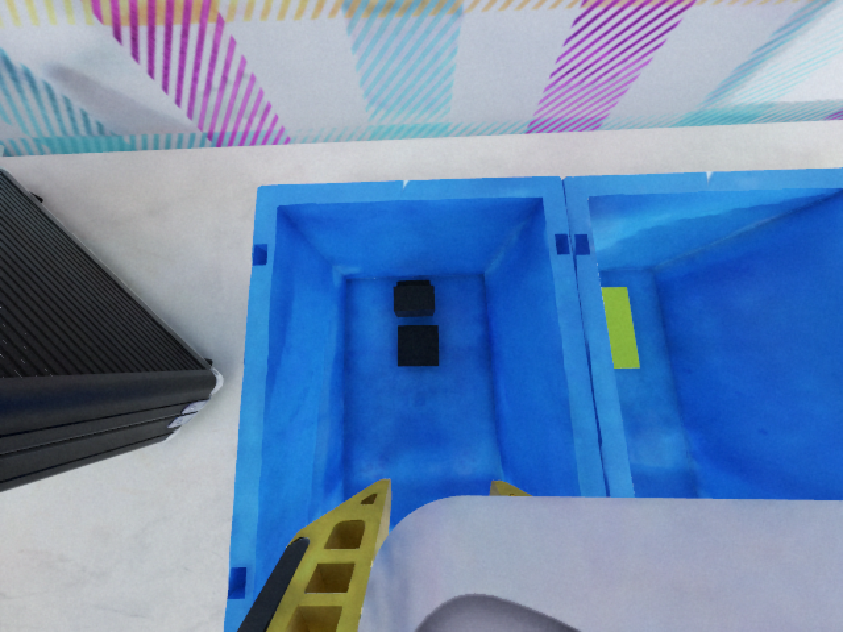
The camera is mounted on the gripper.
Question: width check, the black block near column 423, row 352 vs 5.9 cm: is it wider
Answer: No

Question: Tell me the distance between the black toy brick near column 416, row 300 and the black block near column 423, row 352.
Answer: Roughly 4.0 cm

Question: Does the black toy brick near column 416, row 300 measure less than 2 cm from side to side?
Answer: No

